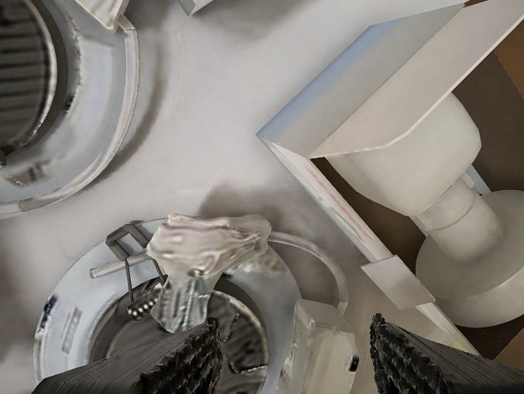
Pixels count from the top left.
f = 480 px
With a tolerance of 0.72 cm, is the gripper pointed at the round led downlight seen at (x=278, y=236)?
No
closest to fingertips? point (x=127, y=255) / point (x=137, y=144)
The closer one is point (x=127, y=255).
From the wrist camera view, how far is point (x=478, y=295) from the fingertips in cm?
I estimate 8 cm.
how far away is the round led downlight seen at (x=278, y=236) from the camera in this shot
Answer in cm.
22 cm.
